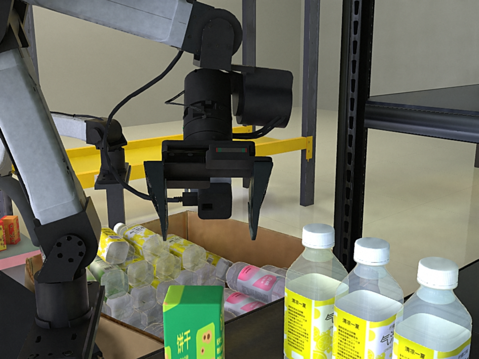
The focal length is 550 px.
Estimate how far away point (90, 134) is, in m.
1.41
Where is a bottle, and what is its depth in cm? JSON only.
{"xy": [448, 333], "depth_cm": 43.6}
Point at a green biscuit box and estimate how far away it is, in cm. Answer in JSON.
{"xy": [204, 338], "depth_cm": 51.6}
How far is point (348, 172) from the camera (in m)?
0.78
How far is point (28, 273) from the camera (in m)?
1.11
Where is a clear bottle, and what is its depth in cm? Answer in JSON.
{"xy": [121, 254], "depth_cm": 118.1}
